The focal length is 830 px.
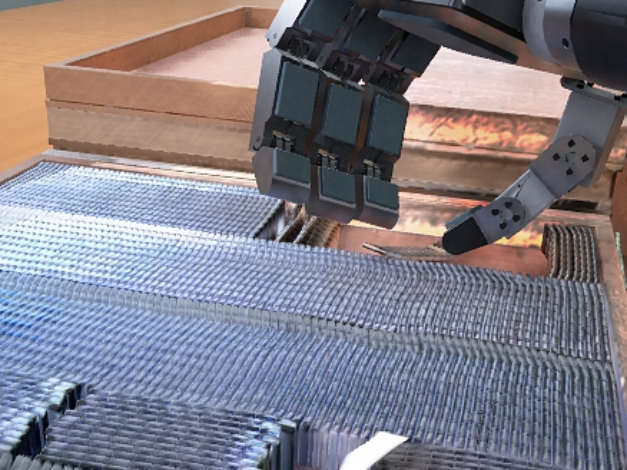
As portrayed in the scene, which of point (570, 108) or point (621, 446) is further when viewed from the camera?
point (570, 108)

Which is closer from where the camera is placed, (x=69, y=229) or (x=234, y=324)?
(x=234, y=324)

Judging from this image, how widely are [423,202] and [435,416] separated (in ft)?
0.779

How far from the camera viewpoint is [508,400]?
12.80 inches

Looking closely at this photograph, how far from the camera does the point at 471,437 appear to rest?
302mm

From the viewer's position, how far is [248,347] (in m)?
0.357

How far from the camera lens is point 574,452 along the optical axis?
0.297m

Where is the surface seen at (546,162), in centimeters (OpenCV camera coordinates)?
(11.5, -3.6, 41.2)

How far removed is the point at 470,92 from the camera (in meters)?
0.668

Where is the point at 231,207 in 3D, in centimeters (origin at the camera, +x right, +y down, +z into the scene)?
(-5.1, -1.7, 51.7)

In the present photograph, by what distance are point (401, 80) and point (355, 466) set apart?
292 mm

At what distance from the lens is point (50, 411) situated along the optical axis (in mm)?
310

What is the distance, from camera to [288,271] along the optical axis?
43.1cm

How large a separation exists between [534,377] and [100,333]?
0.614ft

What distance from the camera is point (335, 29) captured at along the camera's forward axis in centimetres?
45.8

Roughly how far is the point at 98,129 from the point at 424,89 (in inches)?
10.10

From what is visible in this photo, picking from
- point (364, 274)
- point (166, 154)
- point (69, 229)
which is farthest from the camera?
point (166, 154)

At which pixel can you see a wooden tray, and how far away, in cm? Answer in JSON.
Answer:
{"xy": [214, 144], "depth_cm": 57.6}

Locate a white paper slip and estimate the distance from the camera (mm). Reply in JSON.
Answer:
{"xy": [377, 450], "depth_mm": 276}
